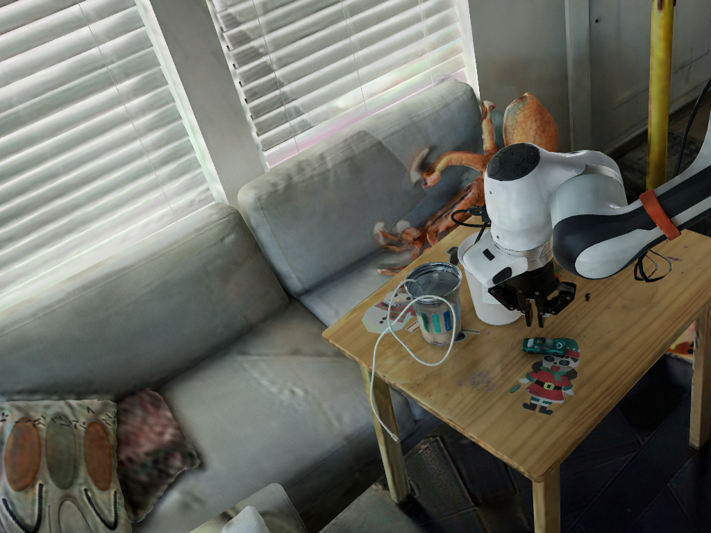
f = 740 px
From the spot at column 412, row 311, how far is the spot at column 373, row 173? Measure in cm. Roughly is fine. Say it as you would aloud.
Ninety-six centimetres
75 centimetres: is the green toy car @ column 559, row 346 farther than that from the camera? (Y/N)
Y
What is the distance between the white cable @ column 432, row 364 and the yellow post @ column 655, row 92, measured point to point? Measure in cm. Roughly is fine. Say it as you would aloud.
One hundred sixty-nine centimetres
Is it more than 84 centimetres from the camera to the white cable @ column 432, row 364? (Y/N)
Y
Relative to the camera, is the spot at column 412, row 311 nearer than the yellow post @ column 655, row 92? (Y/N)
Y
